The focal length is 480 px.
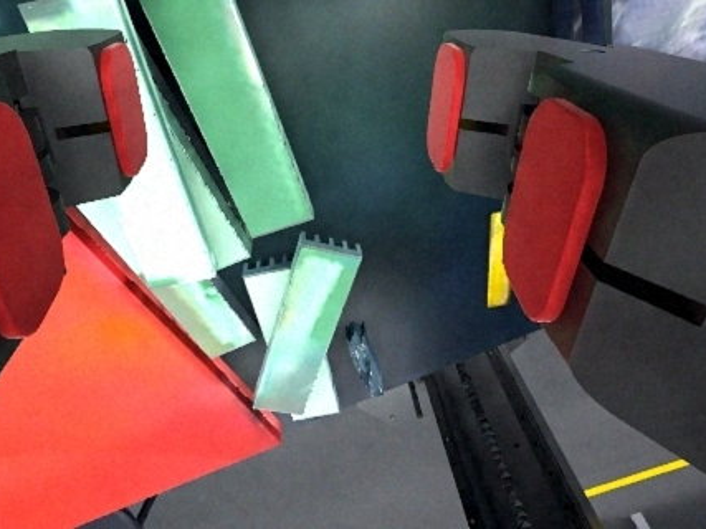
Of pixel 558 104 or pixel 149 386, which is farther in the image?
pixel 149 386

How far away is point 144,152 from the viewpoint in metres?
0.146

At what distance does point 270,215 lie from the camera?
298 mm

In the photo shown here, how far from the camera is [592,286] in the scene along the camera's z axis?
0.069m

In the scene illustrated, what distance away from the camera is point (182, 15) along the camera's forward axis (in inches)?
9.19

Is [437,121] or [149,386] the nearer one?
[437,121]

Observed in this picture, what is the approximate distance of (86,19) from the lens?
0.702 ft

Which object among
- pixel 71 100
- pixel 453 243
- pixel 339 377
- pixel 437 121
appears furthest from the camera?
pixel 339 377

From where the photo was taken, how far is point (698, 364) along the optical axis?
2.39 inches

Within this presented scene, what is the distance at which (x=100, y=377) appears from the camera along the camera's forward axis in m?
0.373

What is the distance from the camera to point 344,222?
1.138 ft

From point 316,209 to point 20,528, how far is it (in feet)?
1.513

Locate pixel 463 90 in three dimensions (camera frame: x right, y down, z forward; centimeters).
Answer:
(2.9, -4.6, 12.8)

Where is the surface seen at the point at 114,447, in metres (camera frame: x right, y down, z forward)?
(-0.215, 0.165, 0.419)

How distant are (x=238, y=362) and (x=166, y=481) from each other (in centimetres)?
15.5

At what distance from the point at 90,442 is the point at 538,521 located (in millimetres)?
507

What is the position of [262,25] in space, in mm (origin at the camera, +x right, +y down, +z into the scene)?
(-52, -137, 272)

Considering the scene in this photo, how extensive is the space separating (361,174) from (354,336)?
129 mm

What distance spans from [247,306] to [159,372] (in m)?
0.089

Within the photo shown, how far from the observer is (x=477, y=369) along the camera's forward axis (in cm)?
78.6

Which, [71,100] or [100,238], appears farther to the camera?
[100,238]

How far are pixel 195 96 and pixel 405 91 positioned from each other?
5.04 inches

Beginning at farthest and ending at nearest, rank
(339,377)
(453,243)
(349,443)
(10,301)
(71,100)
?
(349,443) > (339,377) > (453,243) > (71,100) > (10,301)
